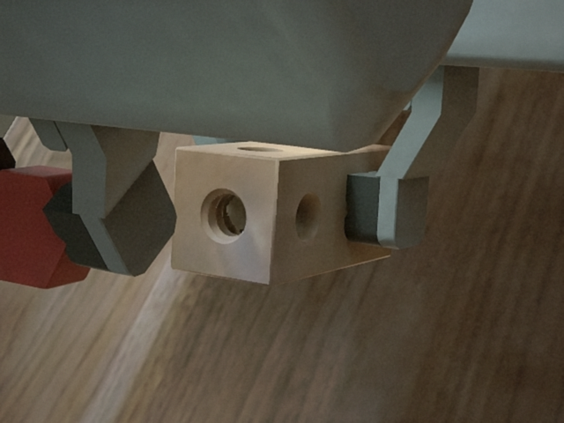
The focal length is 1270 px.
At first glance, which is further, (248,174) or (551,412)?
(551,412)

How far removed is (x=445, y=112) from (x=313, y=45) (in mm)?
152

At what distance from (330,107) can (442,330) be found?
0.788ft

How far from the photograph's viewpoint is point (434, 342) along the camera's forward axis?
15.48 inches

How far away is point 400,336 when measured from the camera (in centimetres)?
39.9

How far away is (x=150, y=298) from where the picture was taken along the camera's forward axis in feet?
1.468

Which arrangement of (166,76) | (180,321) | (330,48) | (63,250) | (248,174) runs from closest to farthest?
(330,48) < (166,76) < (63,250) < (248,174) < (180,321)

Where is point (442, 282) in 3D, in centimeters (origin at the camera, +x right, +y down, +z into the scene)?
(5.1, 2.3, 40.5)

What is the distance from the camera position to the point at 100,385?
433 mm

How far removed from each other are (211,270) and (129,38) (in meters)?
0.133

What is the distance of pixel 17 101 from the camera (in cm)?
19.9

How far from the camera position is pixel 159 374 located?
426 millimetres

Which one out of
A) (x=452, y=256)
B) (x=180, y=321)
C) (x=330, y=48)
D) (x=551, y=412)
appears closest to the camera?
(x=330, y=48)

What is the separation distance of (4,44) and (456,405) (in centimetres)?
22.6

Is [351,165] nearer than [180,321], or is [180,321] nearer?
[351,165]

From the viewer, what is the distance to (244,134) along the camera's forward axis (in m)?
0.178

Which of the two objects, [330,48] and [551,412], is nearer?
[330,48]

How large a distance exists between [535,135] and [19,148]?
0.216 meters

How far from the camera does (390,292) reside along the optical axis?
1.346 feet

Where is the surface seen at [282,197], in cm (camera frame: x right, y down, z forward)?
(0.0, -0.3, 29.3)

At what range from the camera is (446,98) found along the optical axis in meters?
0.303

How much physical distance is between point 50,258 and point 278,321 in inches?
7.16

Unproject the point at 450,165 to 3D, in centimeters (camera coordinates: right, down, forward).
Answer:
(5.7, -1.6, 43.1)
